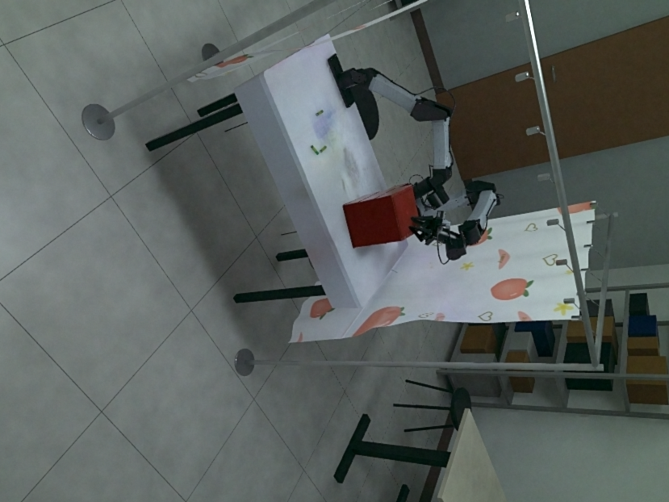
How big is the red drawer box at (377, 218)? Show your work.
True size ≈ 28.4 cm
Opposite edges: (347, 226), (417, 208)
Apparent size = √((417 − 347)² + (226 − 208)²) = 72 px
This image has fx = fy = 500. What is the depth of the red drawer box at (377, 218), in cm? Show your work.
Distance = focal length × true size / apparent size = 500 × 28.4 / 72 = 197.2 cm
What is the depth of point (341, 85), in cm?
197.9
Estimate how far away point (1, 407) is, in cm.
166.3
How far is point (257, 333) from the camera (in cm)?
264.5
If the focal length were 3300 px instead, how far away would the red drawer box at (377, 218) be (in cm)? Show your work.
Distance = focal length × true size / apparent size = 3300 × 28.4 / 72 = 1301.7 cm
